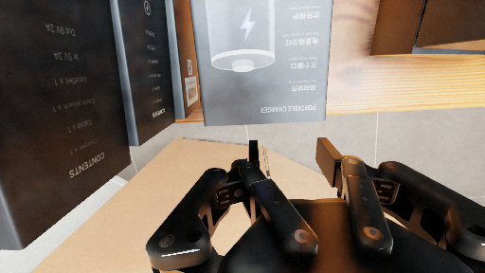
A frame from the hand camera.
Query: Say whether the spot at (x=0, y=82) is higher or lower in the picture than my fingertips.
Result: higher
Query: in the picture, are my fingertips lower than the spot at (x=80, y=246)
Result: no
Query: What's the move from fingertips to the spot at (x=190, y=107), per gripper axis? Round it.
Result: left by 8 cm; up by 3 cm; forward by 3 cm
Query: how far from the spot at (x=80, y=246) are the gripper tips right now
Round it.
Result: approximately 44 cm
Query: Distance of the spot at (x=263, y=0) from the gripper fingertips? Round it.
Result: approximately 11 cm
